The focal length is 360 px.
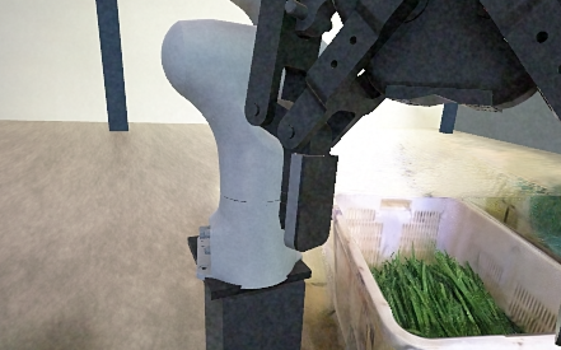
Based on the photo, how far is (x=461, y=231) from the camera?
1040 mm

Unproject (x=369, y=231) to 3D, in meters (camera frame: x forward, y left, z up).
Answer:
(1.104, -0.294, -0.181)

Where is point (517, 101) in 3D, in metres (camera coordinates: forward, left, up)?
(0.091, -0.066, 0.020)

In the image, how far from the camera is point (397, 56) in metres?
0.10

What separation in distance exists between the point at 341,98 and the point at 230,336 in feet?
1.81

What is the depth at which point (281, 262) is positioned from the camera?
0.60 m

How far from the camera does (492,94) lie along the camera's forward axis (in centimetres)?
8.8

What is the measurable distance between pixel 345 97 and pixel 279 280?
0.51 meters

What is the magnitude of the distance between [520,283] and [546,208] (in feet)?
1.76

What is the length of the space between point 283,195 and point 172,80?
0.41 meters

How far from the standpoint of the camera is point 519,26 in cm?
7.7

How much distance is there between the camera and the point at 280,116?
0.14m

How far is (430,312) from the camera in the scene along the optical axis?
2.418 ft

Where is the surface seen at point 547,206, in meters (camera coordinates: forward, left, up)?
(1.134, -0.958, -0.114)

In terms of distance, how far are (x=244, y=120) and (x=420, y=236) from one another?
834mm

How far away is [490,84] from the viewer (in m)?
0.09

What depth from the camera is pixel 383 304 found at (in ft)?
1.80
